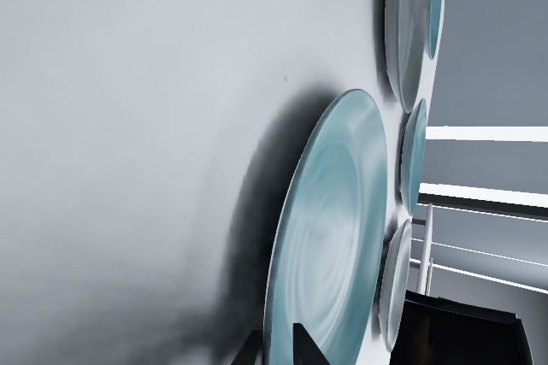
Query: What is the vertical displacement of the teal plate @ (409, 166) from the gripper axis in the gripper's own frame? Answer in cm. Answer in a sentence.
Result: You need 1.8 centimetres up.
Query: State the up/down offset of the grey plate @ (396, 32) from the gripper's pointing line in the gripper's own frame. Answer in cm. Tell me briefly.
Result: Should be 14.3 centimetres up.
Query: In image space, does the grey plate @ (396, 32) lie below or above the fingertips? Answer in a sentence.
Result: In the photo, the grey plate @ (396, 32) is above the fingertips.
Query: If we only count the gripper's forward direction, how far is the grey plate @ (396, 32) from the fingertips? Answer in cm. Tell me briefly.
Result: Around 14.1 centimetres to go.
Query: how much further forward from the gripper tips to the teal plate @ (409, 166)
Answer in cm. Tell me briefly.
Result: The teal plate @ (409, 166): 26.6 centimetres.
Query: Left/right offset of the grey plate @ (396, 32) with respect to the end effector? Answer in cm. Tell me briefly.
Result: 9.2 centimetres to the right.
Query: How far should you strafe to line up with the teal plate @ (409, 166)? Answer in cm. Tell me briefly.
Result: Probably 17.7 centimetres to the right.
